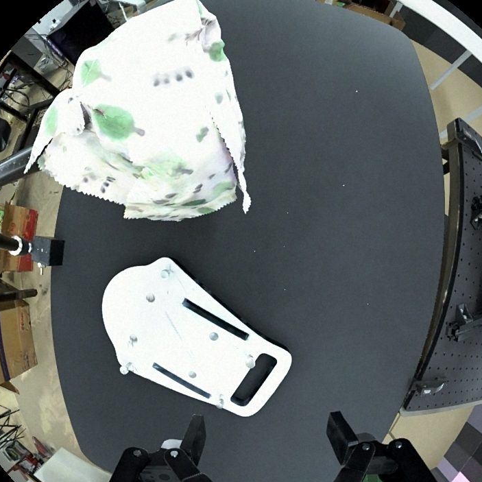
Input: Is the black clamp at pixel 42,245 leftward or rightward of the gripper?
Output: left
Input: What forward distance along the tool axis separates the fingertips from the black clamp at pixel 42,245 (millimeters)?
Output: 112 mm
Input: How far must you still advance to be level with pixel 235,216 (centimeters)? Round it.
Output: 15 cm
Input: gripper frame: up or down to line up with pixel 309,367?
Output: down
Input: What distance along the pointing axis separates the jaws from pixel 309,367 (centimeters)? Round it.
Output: 16 cm
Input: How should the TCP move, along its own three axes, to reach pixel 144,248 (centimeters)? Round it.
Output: 17 cm to the left, then 14 cm up, then 15 cm forward
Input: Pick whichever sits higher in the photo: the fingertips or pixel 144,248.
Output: pixel 144,248
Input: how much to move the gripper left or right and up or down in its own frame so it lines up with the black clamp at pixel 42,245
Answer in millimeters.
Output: 366 mm to the left, then 147 mm up
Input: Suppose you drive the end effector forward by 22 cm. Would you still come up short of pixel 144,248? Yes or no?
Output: no
